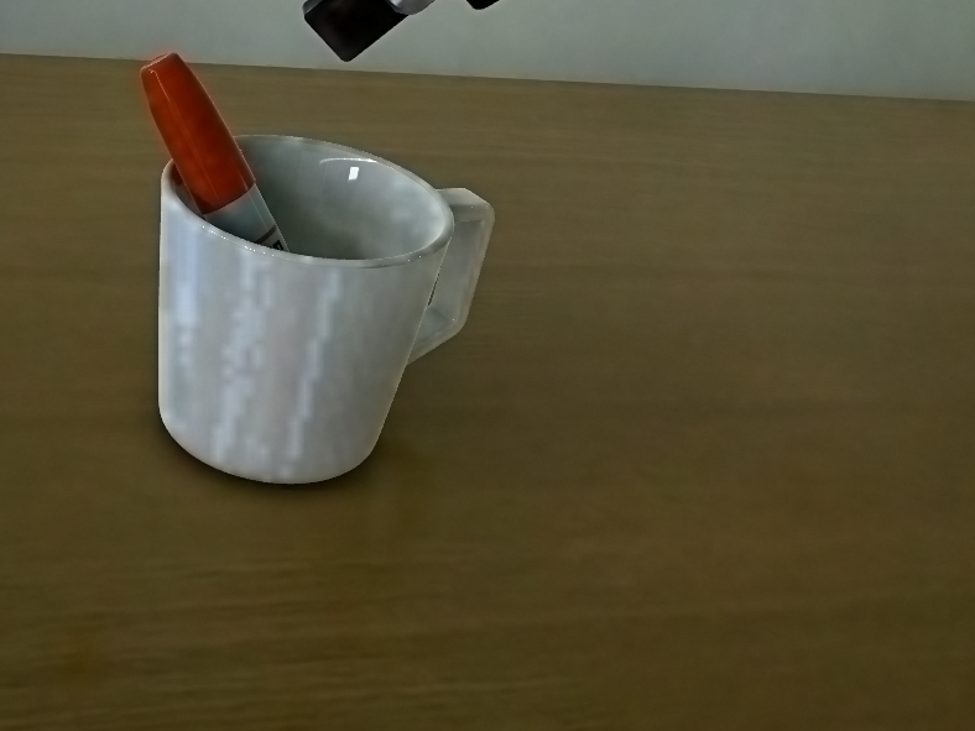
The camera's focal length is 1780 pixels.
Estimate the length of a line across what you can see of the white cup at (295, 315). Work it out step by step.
True span ≈ 12.0 cm
Edges: (249, 478), (343, 146)
Span in the image = √((343 - 249)² + (478 - 146)²) = 345 px
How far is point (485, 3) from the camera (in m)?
0.516
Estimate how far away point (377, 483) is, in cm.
58.9
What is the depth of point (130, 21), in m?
0.914
